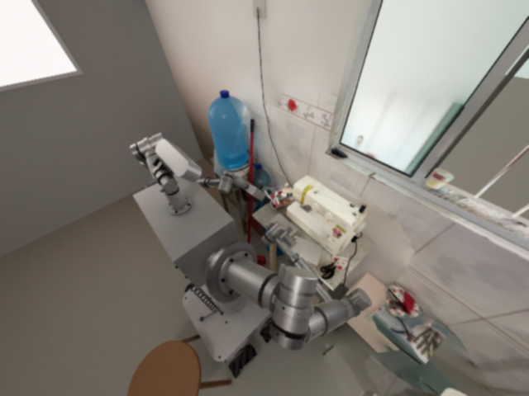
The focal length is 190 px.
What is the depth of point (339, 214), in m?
0.87
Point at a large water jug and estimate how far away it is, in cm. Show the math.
Position in the image: (228, 111)
Edge pixels: (229, 95), (229, 169)
Apparent size = 169 − 95 = 74 px
Actual size ≈ 48.5 cm
Depth = focal length × actual size / apparent size = 190 × 48.5 / 74 = 124.5 cm
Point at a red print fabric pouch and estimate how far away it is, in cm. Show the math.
Position in the image: (404, 306)
Edge pixels: (392, 313), (411, 294)
Apparent size = √((411 − 392)² + (313 − 294)²) = 27 px
Actual size ≈ 14.2 cm
Depth = focal length × actual size / apparent size = 190 × 14.2 / 27 = 99.9 cm
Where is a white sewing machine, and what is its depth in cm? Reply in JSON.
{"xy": [320, 217], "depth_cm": 109.5}
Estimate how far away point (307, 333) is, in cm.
40.9
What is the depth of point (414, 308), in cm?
100.4
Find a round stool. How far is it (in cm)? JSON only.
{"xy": [179, 365], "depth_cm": 96.7}
